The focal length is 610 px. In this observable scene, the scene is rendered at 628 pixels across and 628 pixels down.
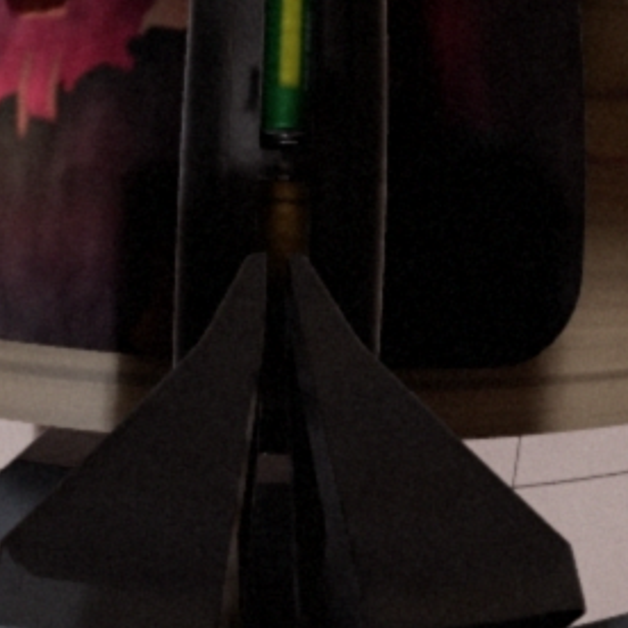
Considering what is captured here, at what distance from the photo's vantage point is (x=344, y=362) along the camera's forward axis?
0.075 metres

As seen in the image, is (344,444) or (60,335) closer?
(344,444)

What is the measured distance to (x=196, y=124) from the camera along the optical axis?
0.117 m

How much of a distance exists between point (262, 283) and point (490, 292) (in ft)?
0.237

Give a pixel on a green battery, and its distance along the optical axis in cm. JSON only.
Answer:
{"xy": [285, 51], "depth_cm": 11.4}

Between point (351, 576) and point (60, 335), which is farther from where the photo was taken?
point (60, 335)

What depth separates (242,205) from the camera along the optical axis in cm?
11.8

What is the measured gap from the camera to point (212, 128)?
0.114 meters

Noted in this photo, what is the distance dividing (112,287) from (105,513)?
0.319ft

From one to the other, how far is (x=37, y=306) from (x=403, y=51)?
0.359 feet

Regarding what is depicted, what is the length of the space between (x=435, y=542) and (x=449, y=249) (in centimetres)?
10.4

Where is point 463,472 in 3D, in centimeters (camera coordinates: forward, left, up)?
(5.7, -1.4, -1.6)

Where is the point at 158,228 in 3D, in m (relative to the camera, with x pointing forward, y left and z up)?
(0.138, 0.036, 0.019)

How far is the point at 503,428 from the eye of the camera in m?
0.155

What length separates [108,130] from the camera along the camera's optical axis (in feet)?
0.437

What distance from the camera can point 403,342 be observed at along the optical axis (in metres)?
0.146

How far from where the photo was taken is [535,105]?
0.462ft
